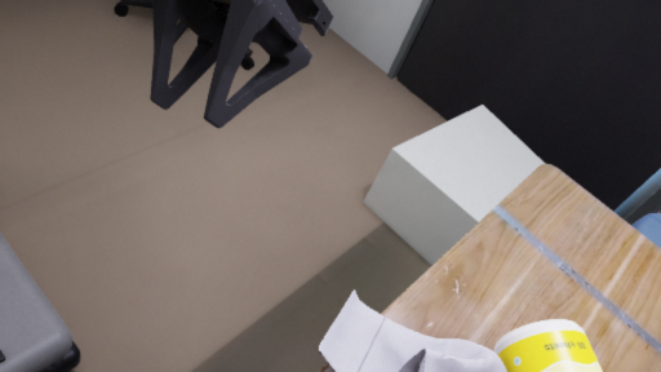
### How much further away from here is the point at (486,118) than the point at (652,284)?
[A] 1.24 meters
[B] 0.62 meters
[A] 1.24 meters

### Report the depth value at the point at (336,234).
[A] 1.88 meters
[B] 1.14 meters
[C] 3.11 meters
[A] 1.88 meters

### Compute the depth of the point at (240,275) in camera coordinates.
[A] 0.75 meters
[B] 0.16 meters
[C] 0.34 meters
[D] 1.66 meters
[D] 1.66 meters

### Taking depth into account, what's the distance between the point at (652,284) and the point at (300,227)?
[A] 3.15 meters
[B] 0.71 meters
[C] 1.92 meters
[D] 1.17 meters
[D] 1.17 meters

